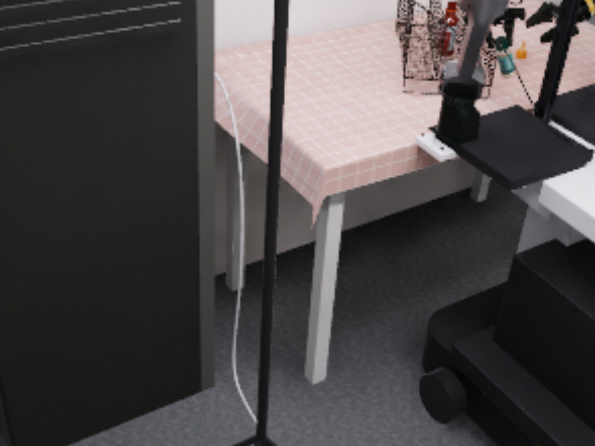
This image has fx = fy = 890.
### Depth estimate for pixel (450, 120), please. Roughly is fine.
2.0 metres

### pixel (243, 3) or pixel (91, 3) nearer to camera
Pixel (91, 3)

### Camera-to-pixel (450, 174) range? Roughly is fine.
3.2 metres

### How far does pixel (117, 319) lie from the point of view of this shot? Roughly is fine.
2.1 metres

### Please tell me the depth of pixel (424, 368) as seen from the camera. Roughly is fine.
2.4 metres

### Compute the depth of pixel (331, 65) in camera coordinates. Roughly is fine.
2.4 metres

